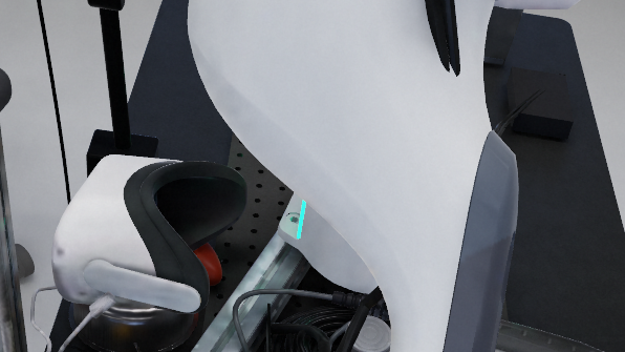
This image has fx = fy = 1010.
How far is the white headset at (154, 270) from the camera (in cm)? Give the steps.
True size ~ 13.7 cm
Edges: (55, 230), (209, 293)
Size in the image = sqrt((209 - 55)**2 + (293 - 230)**2) = 166 px
Depth = focal length * true size / size in the image = 1010 * 13.7 / 166 = 83.4 cm
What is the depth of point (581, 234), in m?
1.176
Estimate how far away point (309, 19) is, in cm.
33.3
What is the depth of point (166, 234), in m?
0.835
